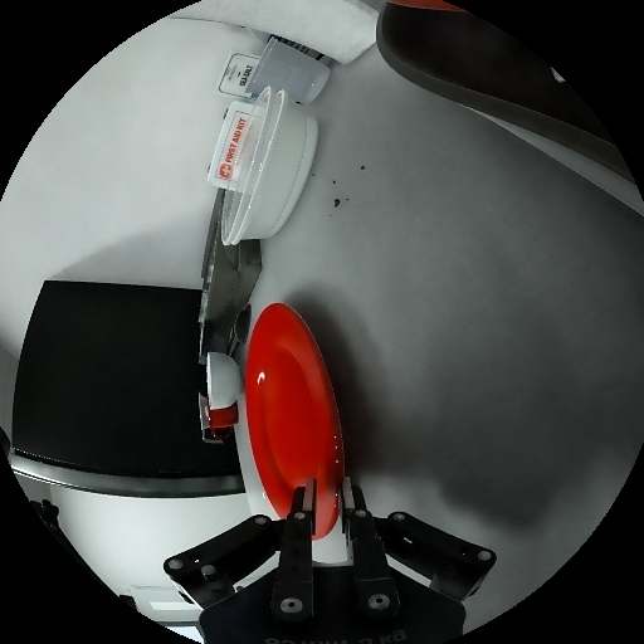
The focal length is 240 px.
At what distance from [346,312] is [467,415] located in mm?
114

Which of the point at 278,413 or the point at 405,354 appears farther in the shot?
the point at 278,413

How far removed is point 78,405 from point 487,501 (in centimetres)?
91.0

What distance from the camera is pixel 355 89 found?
17.3 cm

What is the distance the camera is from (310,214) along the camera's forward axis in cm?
24.4

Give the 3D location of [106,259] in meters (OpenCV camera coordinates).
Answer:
(-0.747, -0.216, 0.558)

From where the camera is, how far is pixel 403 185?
0.429 feet

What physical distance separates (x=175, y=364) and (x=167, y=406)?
0.145 m

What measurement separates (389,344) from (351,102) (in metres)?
0.258

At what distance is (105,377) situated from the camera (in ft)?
1.665

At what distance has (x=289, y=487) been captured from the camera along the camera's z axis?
0.747ft

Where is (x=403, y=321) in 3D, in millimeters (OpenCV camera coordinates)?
(47, 0, 132)

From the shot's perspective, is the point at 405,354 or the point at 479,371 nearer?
the point at 479,371

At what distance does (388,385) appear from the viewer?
13.9cm

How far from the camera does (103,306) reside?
23.45 inches

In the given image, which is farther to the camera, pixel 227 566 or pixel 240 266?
pixel 240 266

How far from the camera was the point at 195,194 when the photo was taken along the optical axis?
0.508 metres
